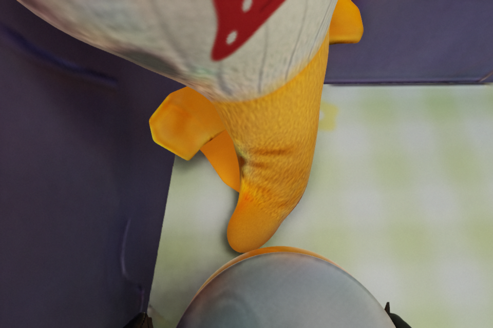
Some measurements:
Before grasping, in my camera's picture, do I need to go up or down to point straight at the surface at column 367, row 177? up
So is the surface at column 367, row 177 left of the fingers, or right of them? right
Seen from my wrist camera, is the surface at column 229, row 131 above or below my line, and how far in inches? 2.0 up
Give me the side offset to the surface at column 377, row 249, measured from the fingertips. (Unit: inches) 2.5 right
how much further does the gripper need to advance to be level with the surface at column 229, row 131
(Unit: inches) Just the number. 2.5
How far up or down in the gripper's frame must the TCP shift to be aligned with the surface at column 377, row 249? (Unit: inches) 0.7 down
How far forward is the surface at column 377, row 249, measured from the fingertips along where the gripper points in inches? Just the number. 2.5
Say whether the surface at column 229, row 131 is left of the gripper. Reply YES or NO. YES.
